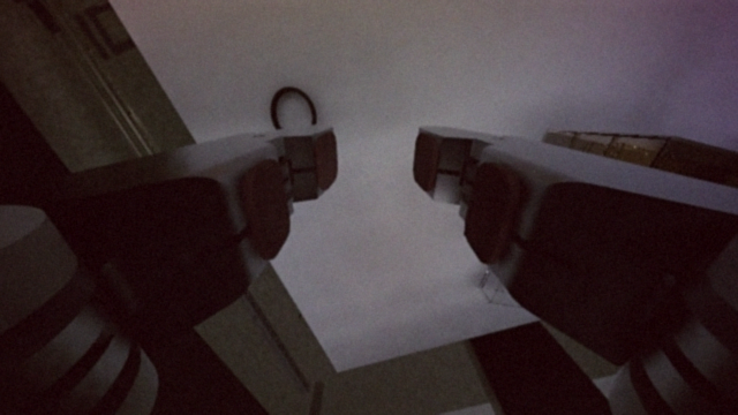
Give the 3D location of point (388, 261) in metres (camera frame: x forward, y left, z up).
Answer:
(0.283, -0.024, -0.068)

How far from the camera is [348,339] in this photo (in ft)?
1.091

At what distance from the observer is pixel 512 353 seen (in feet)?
1.296

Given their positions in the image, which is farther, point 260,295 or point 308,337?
point 308,337

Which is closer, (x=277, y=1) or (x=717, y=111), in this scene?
(x=277, y=1)

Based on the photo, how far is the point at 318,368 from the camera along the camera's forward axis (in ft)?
3.988

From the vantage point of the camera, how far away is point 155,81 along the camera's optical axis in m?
0.700

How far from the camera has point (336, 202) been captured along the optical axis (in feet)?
0.827

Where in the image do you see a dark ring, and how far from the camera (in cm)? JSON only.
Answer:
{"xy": [275, 98], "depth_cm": 20.3}

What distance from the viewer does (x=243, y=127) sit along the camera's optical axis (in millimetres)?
221

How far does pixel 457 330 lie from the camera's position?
1.087ft

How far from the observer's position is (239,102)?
0.212 meters

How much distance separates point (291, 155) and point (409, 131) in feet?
0.503

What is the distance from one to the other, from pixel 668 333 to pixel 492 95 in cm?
23.5

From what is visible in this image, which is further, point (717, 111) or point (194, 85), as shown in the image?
point (717, 111)

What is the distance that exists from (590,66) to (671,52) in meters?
0.073

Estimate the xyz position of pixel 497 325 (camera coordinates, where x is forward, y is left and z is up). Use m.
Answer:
(0.330, -0.190, -0.175)

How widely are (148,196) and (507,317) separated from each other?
407mm
